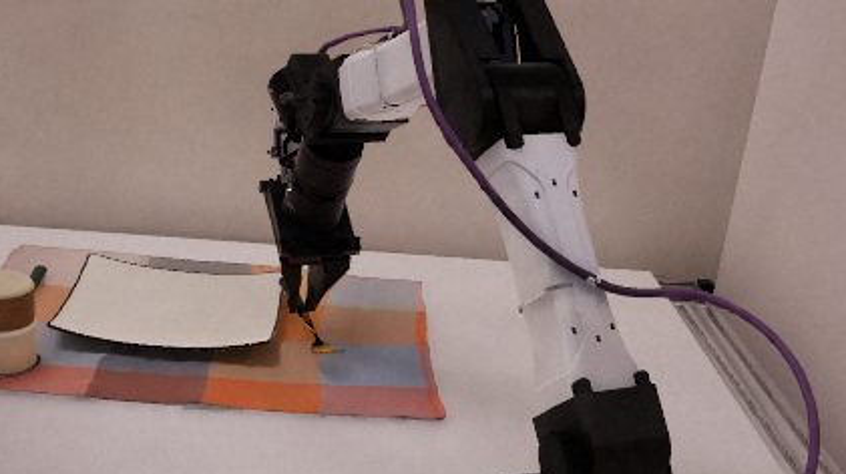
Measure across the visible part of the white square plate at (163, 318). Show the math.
True span ~ 21.8 cm
Opposite edges: (68, 295), (279, 316)
Apparent span = sqrt((279 - 68)**2 + (316 - 295)**2) = 212 px
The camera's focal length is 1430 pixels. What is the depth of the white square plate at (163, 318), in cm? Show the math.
Distance from the camera = focal length * true span / apparent span = 1430 * 21.8 / 212 = 147.0 cm
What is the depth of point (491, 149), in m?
1.029
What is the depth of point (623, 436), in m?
0.974
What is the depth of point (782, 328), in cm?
156.6
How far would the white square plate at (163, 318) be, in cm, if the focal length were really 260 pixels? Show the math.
Distance from the camera = focal length * true span / apparent span = 260 * 21.8 / 212 = 26.7 cm
